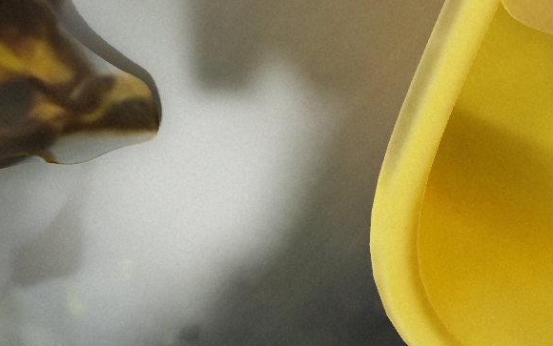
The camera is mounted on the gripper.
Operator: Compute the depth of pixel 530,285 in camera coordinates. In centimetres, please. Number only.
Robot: 17.1
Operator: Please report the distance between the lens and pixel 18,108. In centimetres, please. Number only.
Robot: 18.8
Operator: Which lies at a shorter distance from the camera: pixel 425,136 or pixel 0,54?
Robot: pixel 425,136
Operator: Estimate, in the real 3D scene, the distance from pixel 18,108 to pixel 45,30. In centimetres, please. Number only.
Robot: 2.4
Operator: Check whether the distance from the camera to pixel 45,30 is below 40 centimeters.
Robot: yes
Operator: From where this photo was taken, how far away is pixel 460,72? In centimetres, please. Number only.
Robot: 10.5
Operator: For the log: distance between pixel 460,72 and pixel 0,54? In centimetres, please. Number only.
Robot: 12.8
